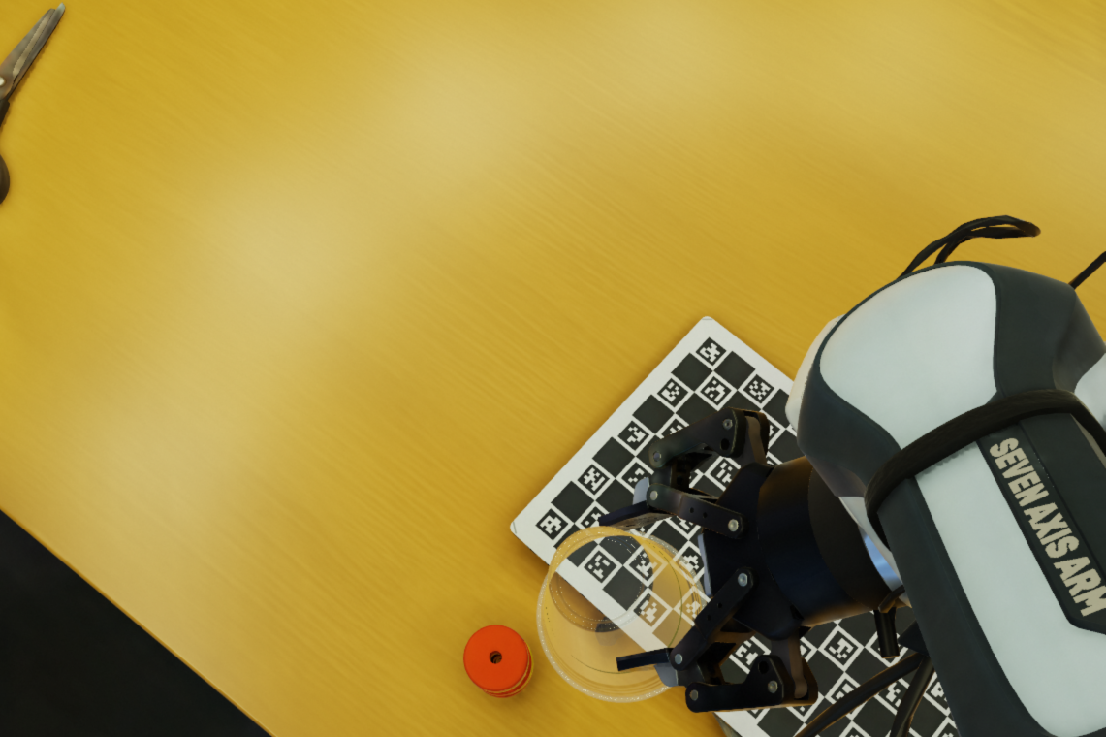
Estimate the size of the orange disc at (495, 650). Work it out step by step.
True size ≈ 3.8 cm
Edge pixels: (495, 624), (495, 692)
Size in pixels = 692 - 624 = 68 px
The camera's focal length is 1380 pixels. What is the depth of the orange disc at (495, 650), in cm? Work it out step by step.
Depth = focal length × true size / size in pixels = 1380 × 3.8 / 68 = 77.1 cm
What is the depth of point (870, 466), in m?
0.406
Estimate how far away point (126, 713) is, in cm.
184.2
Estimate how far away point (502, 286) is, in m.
0.953
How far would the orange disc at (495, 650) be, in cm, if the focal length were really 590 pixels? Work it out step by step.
Depth = focal length × true size / size in pixels = 590 × 3.8 / 68 = 33.0 cm
